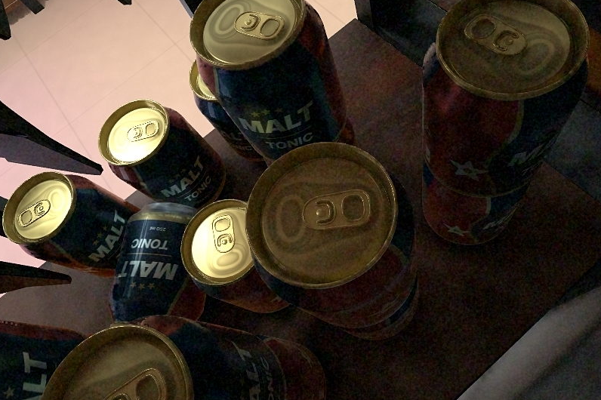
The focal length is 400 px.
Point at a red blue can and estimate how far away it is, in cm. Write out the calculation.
Position in the image: (69, 224)
Opposite edges: (50, 262), (85, 177)
Apparent size = √((85 − 50)² + (262 − 177)²) = 92 px
True size ≈ 6.4 cm
Depth = focal length × true size ÷ apparent size = 400 × 6.4 ÷ 92 = 27.8 cm
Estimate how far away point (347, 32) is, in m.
0.401
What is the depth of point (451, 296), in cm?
29.3
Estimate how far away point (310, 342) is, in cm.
29.9
